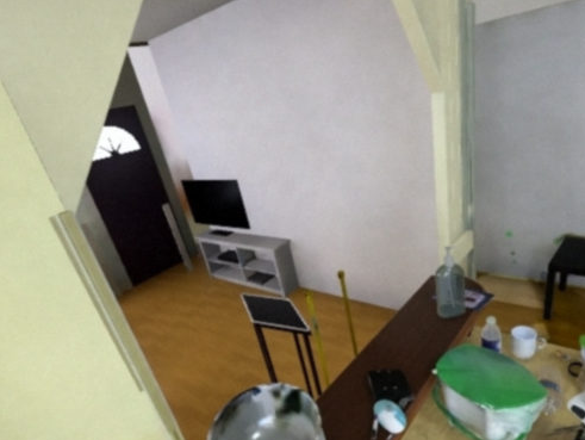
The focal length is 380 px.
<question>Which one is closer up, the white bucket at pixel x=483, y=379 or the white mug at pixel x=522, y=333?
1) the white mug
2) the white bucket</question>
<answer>2) the white bucket</answer>
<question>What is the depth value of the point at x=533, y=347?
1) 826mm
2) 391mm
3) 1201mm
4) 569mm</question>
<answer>3) 1201mm</answer>
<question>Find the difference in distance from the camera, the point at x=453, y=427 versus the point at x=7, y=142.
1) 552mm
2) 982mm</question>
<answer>1) 552mm</answer>
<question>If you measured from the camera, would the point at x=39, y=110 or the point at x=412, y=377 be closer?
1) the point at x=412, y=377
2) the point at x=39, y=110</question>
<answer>2) the point at x=39, y=110</answer>
